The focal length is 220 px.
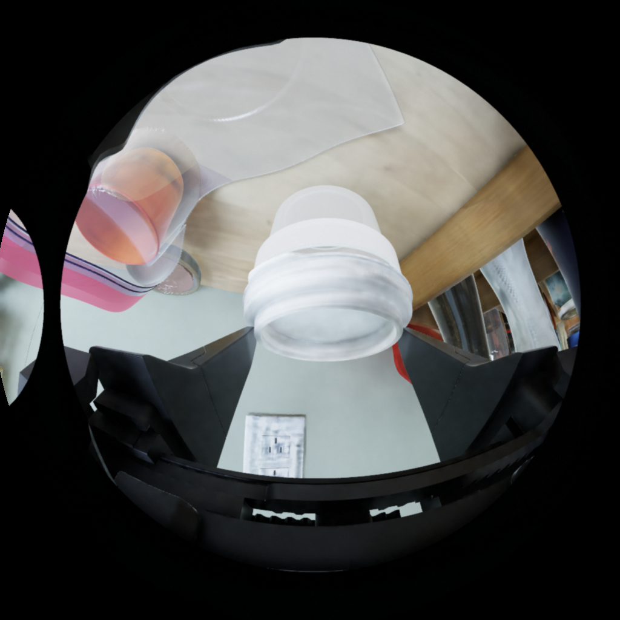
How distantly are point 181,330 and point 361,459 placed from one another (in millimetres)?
279

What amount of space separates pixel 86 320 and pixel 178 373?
280 millimetres

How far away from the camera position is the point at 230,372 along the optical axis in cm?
8.1

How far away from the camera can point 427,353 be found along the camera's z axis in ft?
0.27

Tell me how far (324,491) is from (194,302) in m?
0.27

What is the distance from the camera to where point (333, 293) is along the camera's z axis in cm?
8.1

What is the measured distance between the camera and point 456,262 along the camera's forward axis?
13.5 centimetres

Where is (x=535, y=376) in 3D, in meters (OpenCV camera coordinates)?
(0.068, 0.020, 0.038)

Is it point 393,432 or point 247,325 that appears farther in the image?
point 393,432

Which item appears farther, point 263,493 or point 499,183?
point 499,183

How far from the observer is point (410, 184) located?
4.86 inches

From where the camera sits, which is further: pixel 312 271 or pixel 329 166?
pixel 329 166

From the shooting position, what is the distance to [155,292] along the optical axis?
22.9 centimetres

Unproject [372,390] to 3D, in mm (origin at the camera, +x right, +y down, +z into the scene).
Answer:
(87, 113, 283)

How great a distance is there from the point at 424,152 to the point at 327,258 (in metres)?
0.10

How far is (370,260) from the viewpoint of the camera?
0.08m

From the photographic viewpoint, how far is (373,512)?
20.2 centimetres
